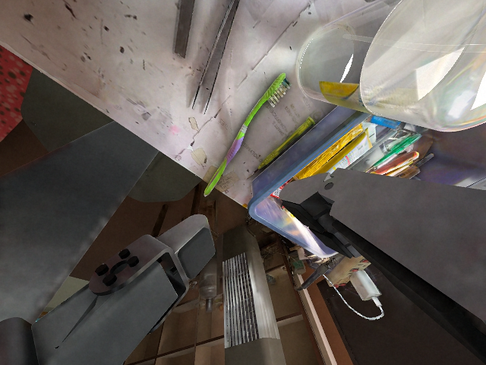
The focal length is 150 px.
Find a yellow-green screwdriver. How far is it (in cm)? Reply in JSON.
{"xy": [275, 152], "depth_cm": 21.6}
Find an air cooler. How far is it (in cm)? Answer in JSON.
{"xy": [257, 327], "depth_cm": 95.7}
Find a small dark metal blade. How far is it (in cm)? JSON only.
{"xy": [182, 42], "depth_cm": 14.2}
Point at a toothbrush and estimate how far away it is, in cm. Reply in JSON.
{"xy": [281, 81], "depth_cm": 16.3}
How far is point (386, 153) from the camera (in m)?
0.247
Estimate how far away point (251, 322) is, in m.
0.986
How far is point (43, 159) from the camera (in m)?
0.255
